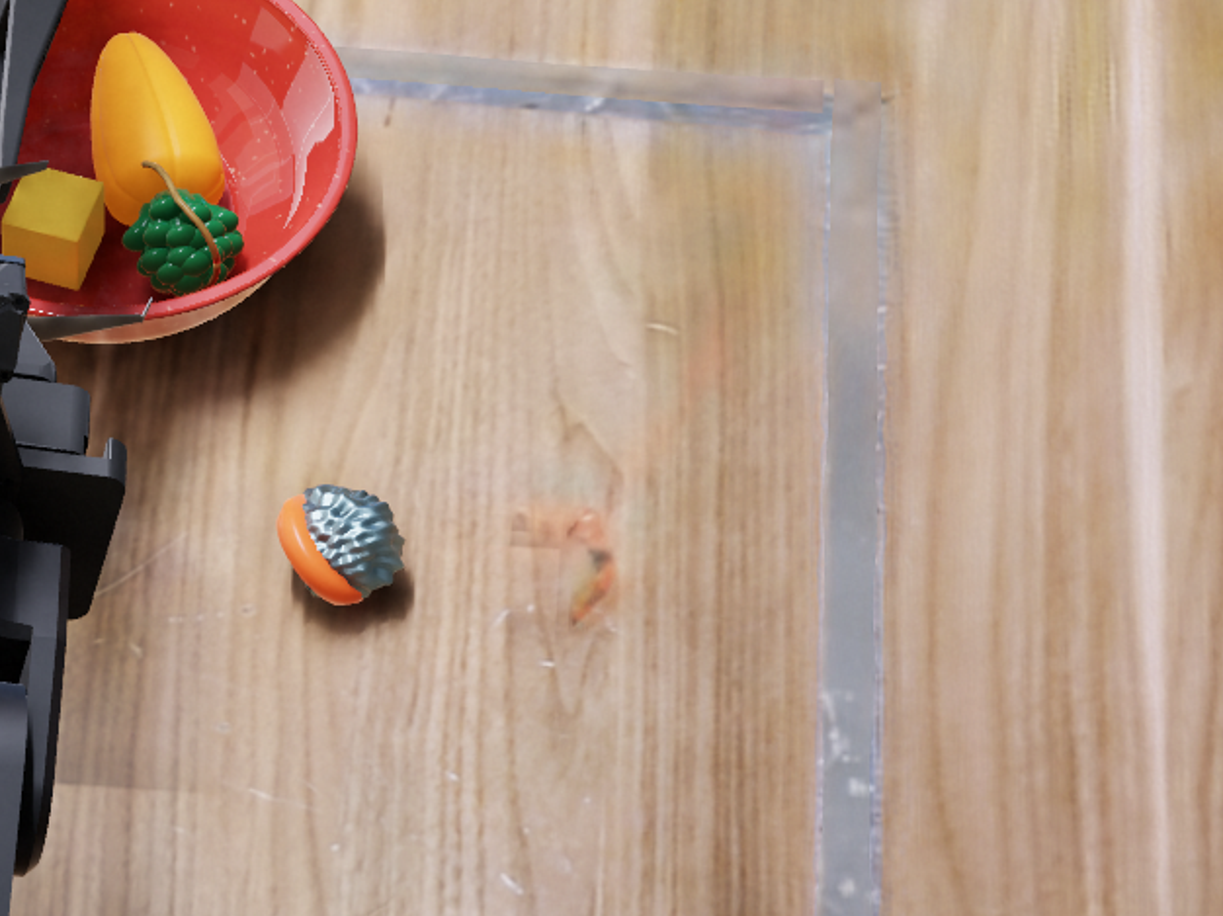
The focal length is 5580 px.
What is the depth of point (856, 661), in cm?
178.2
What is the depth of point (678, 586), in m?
1.794
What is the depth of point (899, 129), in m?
1.928
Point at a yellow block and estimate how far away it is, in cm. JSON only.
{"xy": [63, 237], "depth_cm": 182.0}
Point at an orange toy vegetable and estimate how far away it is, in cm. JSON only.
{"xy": [163, 153], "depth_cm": 182.9}
